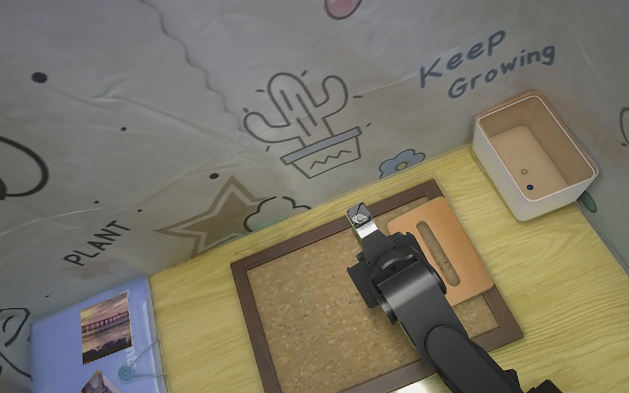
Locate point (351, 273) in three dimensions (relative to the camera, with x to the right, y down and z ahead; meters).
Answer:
(0.049, 0.103, 0.581)

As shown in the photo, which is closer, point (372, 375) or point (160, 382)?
point (372, 375)

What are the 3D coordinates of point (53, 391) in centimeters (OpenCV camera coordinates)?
(-46.6, 34.7, 77.5)

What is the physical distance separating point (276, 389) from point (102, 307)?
379mm

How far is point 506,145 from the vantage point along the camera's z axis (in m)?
0.811

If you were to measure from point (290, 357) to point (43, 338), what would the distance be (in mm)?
487

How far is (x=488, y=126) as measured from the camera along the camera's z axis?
788mm

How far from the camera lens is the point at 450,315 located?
0.477 meters

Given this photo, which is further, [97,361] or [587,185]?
[97,361]

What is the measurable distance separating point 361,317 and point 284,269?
16.2 centimetres

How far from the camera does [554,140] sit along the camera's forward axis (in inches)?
29.48

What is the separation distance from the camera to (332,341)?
0.712 m

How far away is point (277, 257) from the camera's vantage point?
0.795 metres

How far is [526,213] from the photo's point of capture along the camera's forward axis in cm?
70.8

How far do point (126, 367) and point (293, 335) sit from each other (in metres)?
0.303

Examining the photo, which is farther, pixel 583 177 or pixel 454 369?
pixel 583 177

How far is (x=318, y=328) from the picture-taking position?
2.381 feet
